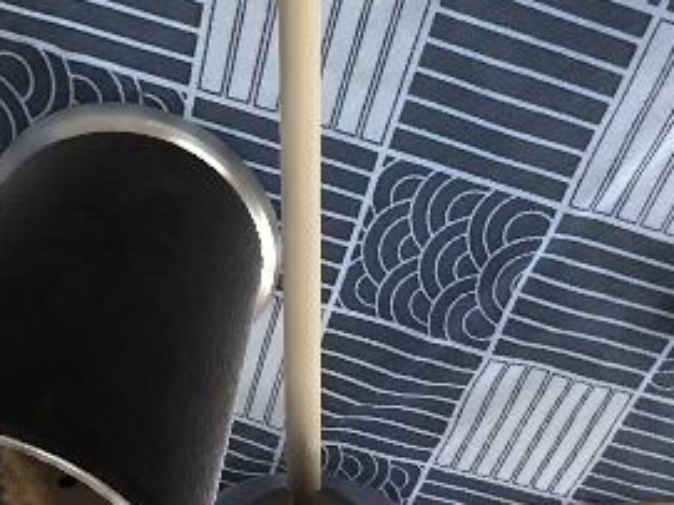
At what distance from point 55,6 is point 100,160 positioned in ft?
0.197

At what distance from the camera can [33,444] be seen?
0.503 ft

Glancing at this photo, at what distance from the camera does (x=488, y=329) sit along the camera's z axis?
0.334 m

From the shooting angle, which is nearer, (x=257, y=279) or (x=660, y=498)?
(x=257, y=279)

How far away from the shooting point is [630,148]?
29.0cm

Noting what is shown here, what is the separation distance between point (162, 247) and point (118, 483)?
0.084m

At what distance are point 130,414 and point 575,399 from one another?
0.244 meters

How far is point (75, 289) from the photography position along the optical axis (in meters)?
0.192

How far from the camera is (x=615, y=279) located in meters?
0.321

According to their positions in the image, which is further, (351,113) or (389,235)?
(389,235)

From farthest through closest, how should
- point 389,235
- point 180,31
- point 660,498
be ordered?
1. point 660,498
2. point 389,235
3. point 180,31

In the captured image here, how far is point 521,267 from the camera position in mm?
317

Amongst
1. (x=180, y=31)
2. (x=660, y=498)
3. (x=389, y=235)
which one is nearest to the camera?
(x=180, y=31)

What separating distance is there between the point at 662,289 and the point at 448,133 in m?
0.118

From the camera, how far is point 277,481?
14.37 inches

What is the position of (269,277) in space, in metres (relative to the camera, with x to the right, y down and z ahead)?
(-0.028, 0.010, 0.312)

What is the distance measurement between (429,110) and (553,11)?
0.054 m

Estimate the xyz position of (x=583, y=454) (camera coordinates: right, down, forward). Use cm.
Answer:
(12.2, 10.0, 37.1)

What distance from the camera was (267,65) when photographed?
0.278 meters

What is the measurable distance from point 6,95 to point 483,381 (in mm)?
236

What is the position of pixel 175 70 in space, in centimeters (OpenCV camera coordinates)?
(-6.0, -6.6, 28.0)

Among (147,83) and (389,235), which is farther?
(389,235)

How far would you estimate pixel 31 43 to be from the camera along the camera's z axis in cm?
27.6
